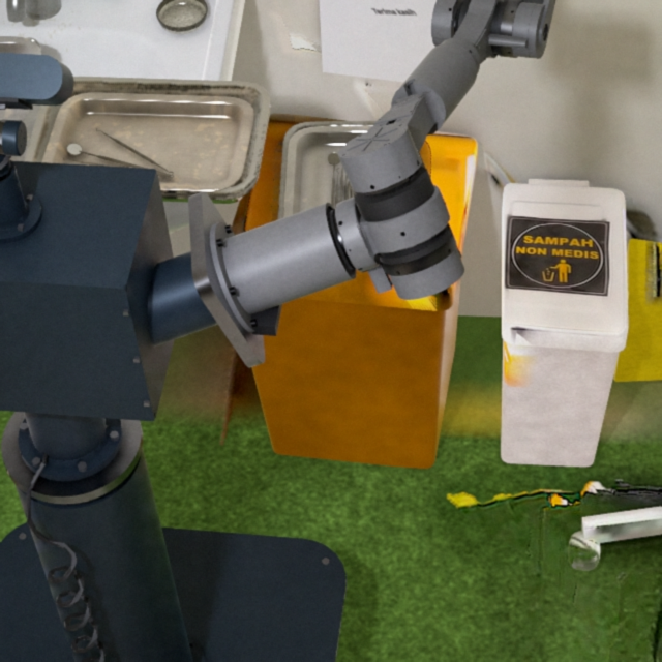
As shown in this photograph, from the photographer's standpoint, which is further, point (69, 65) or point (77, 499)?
point (69, 65)

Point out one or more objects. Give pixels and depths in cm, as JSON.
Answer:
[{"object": "metal tray", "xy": [199, 147], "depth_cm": 237.6}, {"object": "white waste bin", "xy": [557, 219], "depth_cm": 289.9}]

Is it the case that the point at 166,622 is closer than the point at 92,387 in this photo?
No

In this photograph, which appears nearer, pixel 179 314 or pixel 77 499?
pixel 179 314

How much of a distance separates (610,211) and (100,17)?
2.816 feet

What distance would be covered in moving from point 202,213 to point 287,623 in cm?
94.8

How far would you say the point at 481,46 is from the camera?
2.029 meters

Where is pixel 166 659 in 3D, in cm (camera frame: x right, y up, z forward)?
(-21.7, -43.1, 240.7)

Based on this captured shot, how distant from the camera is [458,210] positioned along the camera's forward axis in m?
2.800

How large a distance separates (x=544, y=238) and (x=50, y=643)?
97.7cm

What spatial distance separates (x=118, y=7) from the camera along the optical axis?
2674 mm

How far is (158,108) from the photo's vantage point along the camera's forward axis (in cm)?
242.1

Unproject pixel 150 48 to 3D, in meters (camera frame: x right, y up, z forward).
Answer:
(-0.259, 0.405, 2.627)

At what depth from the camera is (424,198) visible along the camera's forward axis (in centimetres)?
179.7

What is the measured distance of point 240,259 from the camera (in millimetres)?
1832

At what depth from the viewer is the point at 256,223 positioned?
9.105 ft

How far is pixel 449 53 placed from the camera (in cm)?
195.5

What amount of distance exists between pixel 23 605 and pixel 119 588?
482 mm
